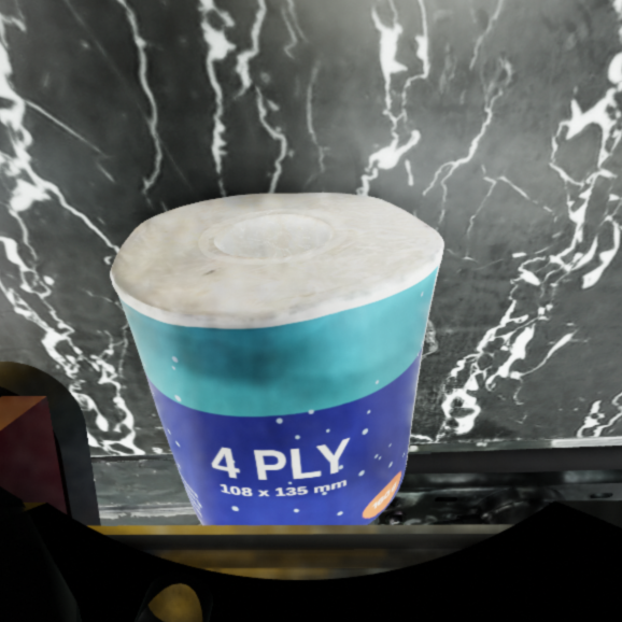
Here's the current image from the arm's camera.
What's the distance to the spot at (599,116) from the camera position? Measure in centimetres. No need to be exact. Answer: ~17 centimetres
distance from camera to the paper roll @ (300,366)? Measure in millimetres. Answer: ~106 millimetres
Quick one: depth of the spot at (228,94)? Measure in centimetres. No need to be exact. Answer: ~16 centimetres
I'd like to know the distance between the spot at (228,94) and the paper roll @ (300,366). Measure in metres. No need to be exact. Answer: ~0.12 metres
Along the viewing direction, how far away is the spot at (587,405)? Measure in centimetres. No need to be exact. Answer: ~27 centimetres
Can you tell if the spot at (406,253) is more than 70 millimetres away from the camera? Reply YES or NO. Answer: YES
